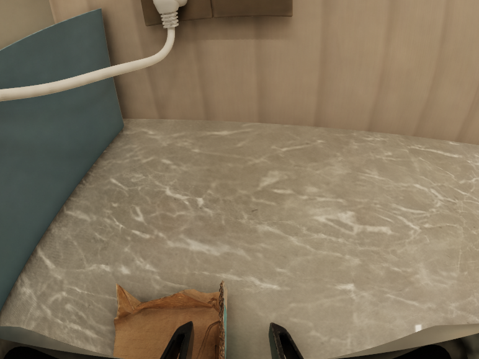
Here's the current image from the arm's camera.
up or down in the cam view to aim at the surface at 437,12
Up.

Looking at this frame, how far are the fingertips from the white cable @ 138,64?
0.204 m.

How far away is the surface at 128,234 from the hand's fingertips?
0.139 m.

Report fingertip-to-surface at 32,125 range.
0.239 m.

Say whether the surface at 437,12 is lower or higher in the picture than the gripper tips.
Higher.

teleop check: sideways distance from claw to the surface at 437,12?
0.233 m right.

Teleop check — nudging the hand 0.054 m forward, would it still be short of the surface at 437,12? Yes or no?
Yes.

